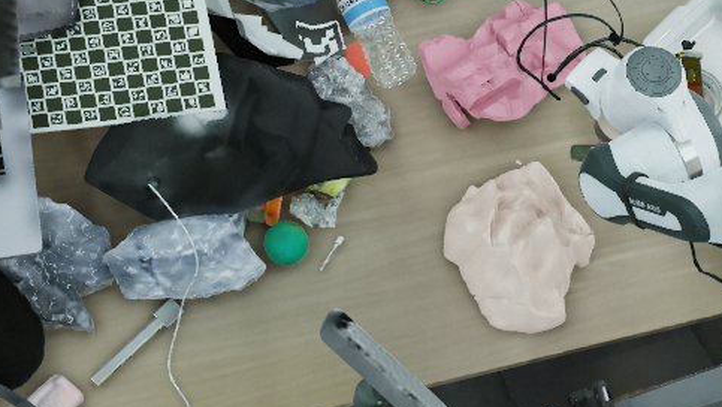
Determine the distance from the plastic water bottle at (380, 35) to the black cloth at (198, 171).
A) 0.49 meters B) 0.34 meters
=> B) 0.34 meters
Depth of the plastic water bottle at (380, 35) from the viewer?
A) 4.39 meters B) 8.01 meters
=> A) 4.39 meters
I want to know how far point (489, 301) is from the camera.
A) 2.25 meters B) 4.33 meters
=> B) 4.33 meters
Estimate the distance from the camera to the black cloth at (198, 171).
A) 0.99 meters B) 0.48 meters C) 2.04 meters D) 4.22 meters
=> D) 4.22 meters
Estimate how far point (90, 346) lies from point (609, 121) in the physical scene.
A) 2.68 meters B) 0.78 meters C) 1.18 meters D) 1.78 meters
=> B) 0.78 meters
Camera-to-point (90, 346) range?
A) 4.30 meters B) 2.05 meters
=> A) 4.30 meters
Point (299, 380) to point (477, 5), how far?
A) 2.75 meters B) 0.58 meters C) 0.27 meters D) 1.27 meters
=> B) 0.58 meters
